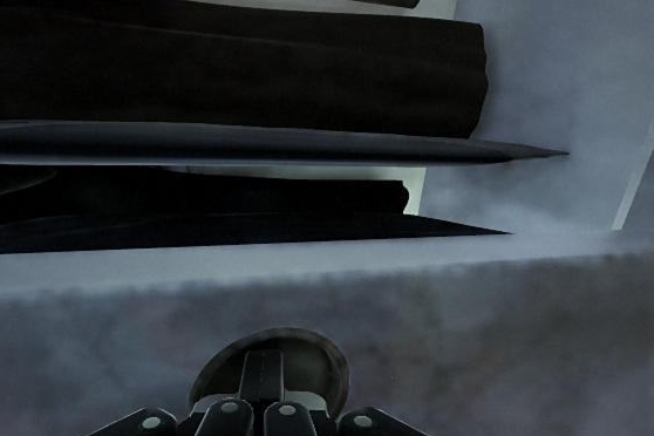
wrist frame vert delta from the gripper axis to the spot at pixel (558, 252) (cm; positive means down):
-4.2
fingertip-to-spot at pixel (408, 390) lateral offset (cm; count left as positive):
-6.0
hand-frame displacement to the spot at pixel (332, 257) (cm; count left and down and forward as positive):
[-2.5, -4.4, 0.7]
